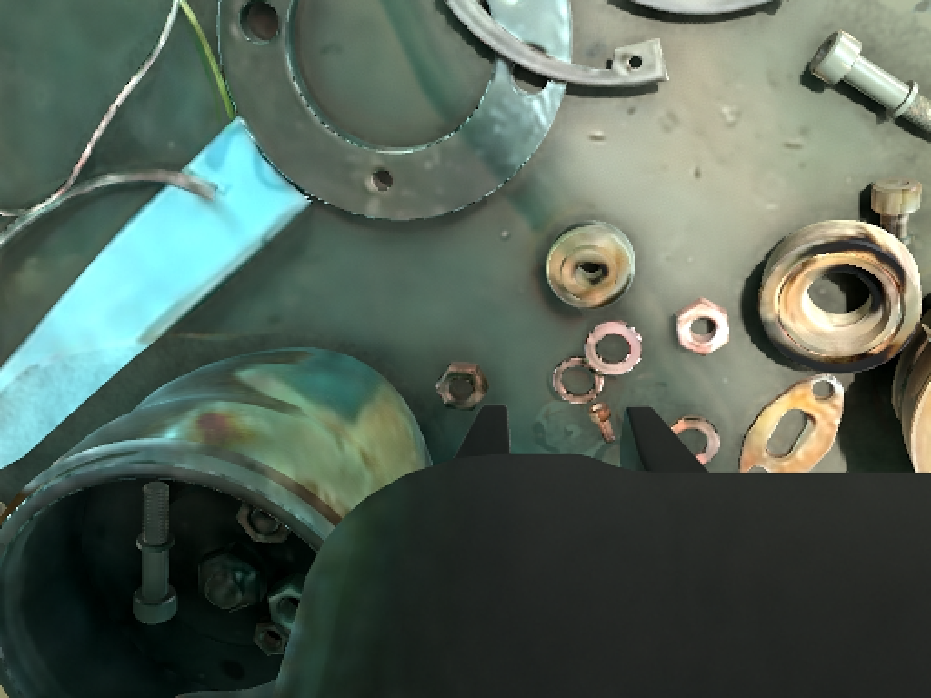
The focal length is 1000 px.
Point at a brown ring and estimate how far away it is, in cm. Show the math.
Pixel: (857, 253)
Edge pixels: (840, 220), (840, 373)
Size in the image = 373 − 220 = 153 px
Actual size ≈ 3.5 cm
Depth = focal length × actual size ÷ size in the image = 1000 × 3.5 ÷ 153 = 22.9 cm
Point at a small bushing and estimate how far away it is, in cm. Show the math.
Pixel: (600, 284)
Edge pixels: (545, 264), (634, 264)
Size in the image = 634 − 545 = 89 px
Actual size ≈ 2.1 cm
Depth = focal length × actual size ÷ size in the image = 1000 × 2.1 ÷ 89 = 23.6 cm
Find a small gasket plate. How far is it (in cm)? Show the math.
Pixel: (810, 448)
Edge pixels: (759, 465), (840, 383)
Size in the image = √((840 − 759)² + (465 − 383)²) = 115 px
Actual size ≈ 2.9 cm
Depth = focal length × actual size ÷ size in the image = 1000 × 2.9 ÷ 115 = 25.2 cm
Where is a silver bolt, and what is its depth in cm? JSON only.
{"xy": [857, 73], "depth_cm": 20.8}
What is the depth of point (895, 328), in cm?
22.0
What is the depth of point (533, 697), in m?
0.030
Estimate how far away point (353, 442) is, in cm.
22.2
